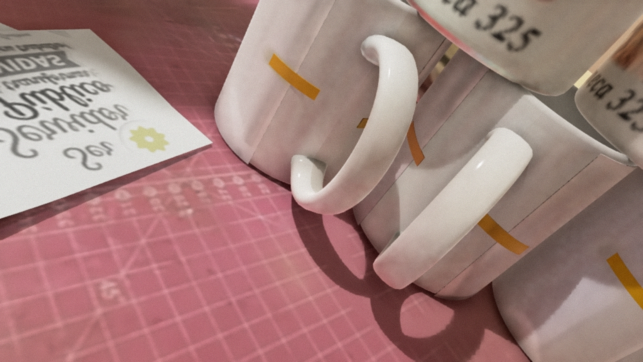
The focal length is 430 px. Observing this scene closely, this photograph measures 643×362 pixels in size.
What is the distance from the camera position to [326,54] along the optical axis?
6.53 inches

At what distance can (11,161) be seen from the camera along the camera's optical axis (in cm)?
14.1

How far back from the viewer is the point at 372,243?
206 millimetres

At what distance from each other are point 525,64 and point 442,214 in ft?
0.193

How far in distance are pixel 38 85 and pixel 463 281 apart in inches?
7.68

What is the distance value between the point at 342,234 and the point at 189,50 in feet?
0.462

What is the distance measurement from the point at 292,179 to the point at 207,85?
0.083 m

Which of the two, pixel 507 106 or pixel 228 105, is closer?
pixel 507 106

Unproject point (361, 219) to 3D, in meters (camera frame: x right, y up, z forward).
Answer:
(0.019, -0.019, 0.210)

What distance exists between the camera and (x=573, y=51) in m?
0.143

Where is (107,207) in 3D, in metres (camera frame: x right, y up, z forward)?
(-0.075, -0.009, 0.152)

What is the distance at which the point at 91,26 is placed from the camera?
22.1cm

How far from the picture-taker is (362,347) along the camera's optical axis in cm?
16.3

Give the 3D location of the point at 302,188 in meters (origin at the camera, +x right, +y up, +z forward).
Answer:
(-0.008, -0.003, 0.185)

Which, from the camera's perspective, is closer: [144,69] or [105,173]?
[105,173]

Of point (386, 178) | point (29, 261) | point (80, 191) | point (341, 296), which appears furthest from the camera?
point (386, 178)

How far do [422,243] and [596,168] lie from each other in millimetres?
71

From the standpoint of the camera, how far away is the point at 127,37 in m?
0.229

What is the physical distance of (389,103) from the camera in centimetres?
14.0

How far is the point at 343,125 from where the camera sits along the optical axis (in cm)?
18.6

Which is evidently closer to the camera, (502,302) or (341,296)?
(341,296)

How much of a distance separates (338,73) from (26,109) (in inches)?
4.58

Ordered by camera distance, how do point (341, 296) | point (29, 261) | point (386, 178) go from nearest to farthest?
point (29, 261) < point (341, 296) < point (386, 178)
